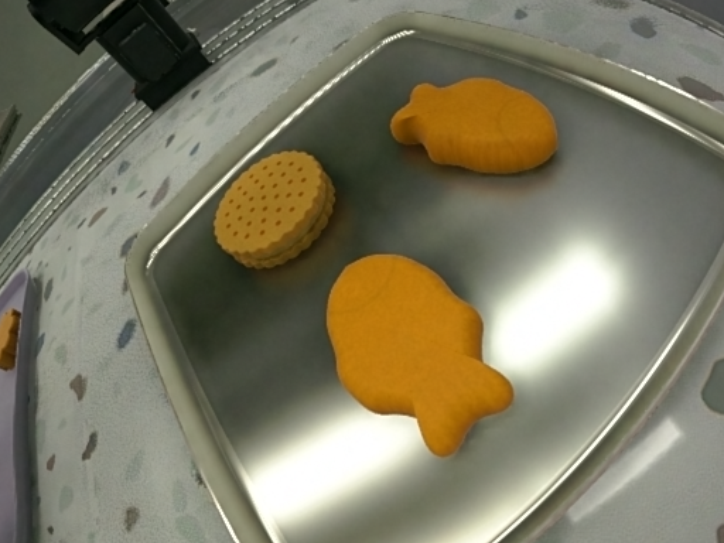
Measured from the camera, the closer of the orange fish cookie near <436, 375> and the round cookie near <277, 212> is the orange fish cookie.
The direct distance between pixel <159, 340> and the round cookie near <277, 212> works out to 6.5 centimetres.
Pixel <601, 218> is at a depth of 10.3 centimetres.
